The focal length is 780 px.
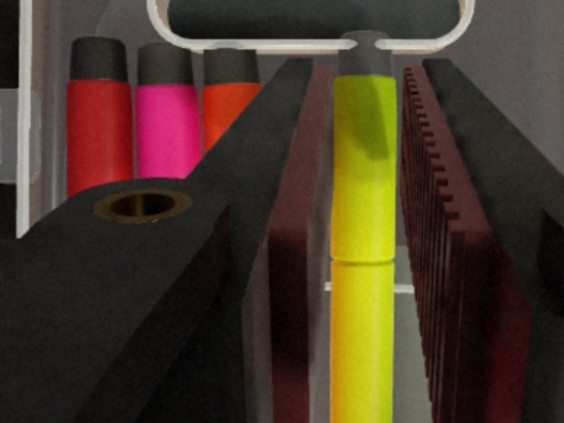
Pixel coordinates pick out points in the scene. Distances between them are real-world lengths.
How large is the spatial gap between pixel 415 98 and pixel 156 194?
58mm

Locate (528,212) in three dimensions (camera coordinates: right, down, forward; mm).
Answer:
(19, 0, 60)

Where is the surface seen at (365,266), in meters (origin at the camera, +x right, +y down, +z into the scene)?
(0.015, 0.010, 0.137)

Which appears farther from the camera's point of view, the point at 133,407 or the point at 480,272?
the point at 480,272

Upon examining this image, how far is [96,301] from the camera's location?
0.122 ft

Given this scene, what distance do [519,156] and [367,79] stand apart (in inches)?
2.55

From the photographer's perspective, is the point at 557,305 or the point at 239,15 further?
the point at 239,15

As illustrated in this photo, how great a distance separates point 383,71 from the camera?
0.136 meters

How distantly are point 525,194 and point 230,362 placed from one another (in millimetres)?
30

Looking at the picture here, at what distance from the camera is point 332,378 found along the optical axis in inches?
5.62

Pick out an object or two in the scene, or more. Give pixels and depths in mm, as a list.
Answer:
- yellow marker (355, 384): 139 mm

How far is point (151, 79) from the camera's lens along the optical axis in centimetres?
14.0

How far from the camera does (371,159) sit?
136mm

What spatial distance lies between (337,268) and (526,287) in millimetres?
93

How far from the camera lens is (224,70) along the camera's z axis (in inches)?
5.45

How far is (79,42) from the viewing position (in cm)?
14.1

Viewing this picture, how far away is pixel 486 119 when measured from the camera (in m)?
0.086

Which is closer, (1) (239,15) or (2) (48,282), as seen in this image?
(2) (48,282)
